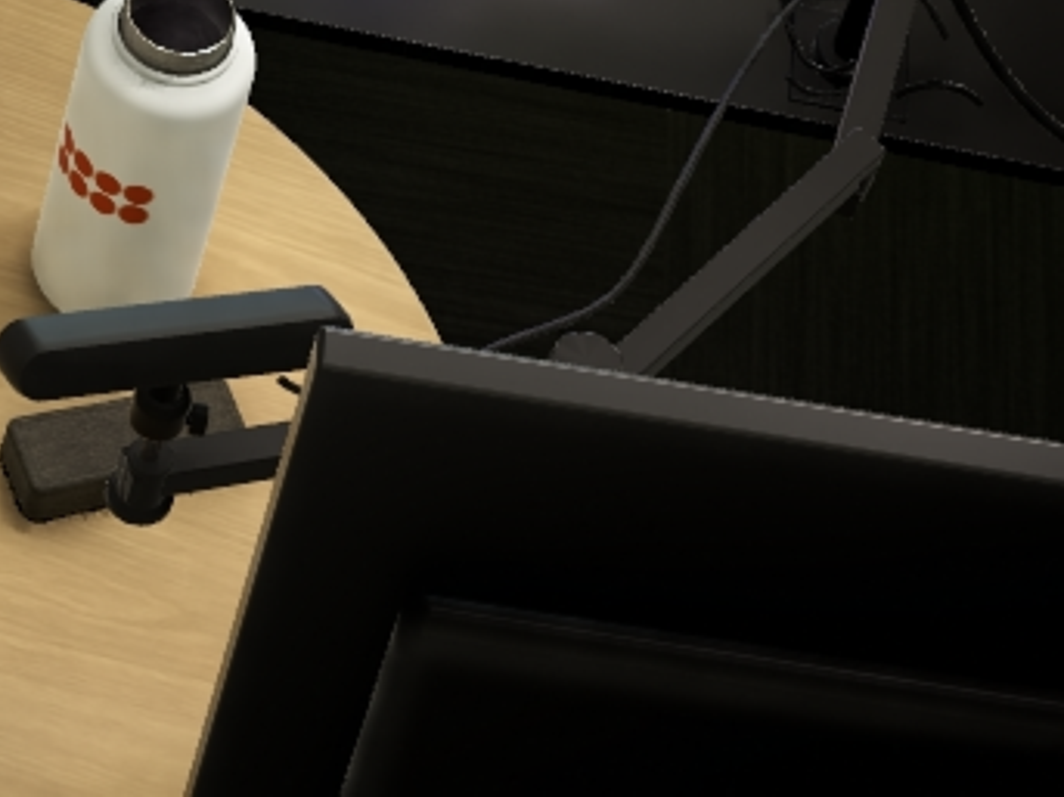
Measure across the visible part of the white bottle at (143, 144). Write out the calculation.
Actual span ~ 9.0 cm
Edges: (62, 125), (229, 165)
Span in the image = sqrt((229 - 62)**2 + (165 - 125)**2) = 172 px
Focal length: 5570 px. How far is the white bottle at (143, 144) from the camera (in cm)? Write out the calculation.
Distance = focal length * actual span / span in the image = 5570 * 9.0 / 172 = 291.5 cm
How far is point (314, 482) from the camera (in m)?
1.890
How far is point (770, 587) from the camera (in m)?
1.919
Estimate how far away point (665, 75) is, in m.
3.188
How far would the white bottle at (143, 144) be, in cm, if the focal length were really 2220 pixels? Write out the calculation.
Distance = focal length * actual span / span in the image = 2220 * 9.0 / 172 = 116.2 cm
